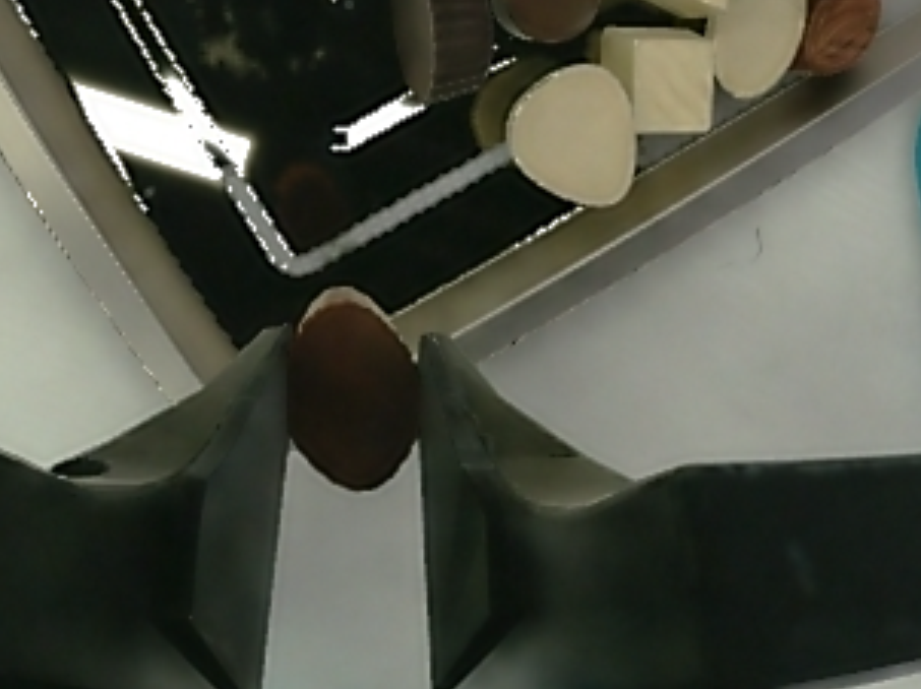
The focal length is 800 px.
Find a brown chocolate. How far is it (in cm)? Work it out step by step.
Position in the image: (349, 416)
Edge pixels: (287, 390), (420, 390)
Size in pixels = 420 - 287 = 133 px
Real size ≈ 2.4 cm
Depth = focal length * real size / size in pixels = 800 * 2.4 / 133 = 14.4 cm
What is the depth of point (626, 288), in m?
0.218
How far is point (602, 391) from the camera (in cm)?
22.7
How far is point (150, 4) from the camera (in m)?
0.175
